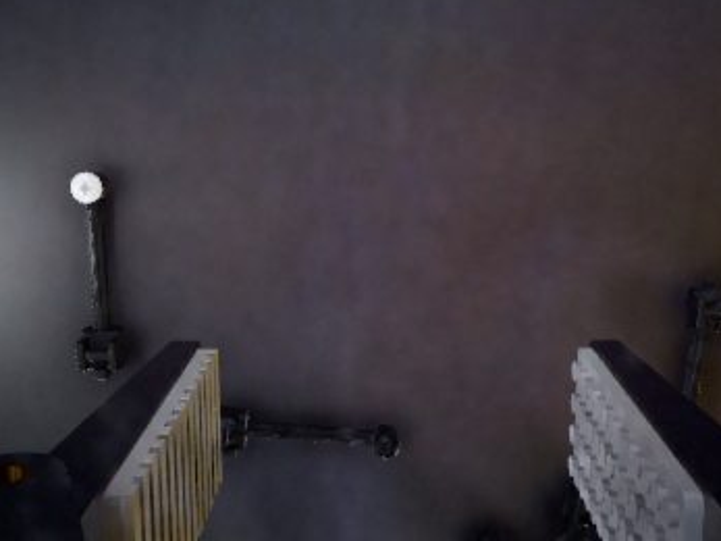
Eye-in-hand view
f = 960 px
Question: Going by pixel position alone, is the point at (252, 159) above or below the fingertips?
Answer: Above.

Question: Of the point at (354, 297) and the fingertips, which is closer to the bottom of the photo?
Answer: The fingertips.

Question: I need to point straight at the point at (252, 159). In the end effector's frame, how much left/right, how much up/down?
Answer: 33 mm to the left, 32 mm up.

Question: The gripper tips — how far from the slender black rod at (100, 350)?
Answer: 102 mm.

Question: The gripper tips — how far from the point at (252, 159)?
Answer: 96 mm.

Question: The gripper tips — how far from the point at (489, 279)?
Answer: 88 mm.

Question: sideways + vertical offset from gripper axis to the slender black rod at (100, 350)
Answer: 69 mm to the left, 12 mm down.

